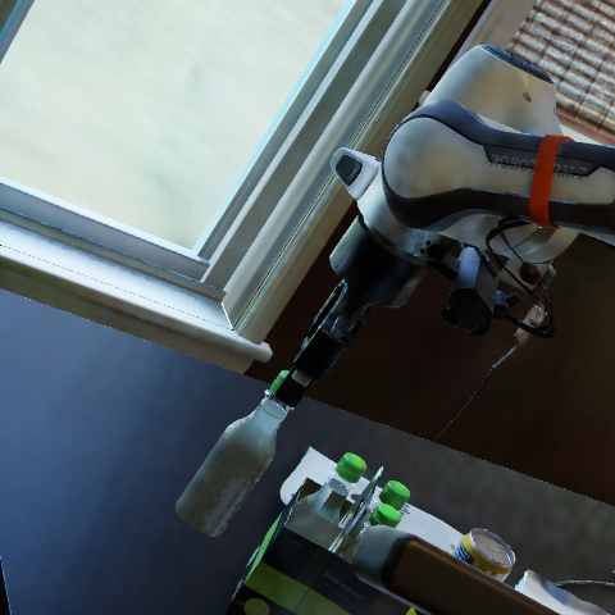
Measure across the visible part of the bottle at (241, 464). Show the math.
Physical span ~ 4.9 cm
Opposite edges: (214, 446), (260, 477)
Span in the image = sqrt((260 - 214)**2 + (477 - 446)**2) = 55 px
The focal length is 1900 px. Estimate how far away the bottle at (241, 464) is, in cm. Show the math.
Distance from the camera = focal length * physical span / span in the image = 1900 * 4.9 / 55 = 169.3 cm
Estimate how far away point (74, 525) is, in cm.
177.3
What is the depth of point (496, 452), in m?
3.173
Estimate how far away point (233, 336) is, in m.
2.857
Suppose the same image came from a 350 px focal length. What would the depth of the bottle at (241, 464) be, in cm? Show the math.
Distance from the camera = focal length * physical span / span in the image = 350 * 4.9 / 55 = 31.2 cm
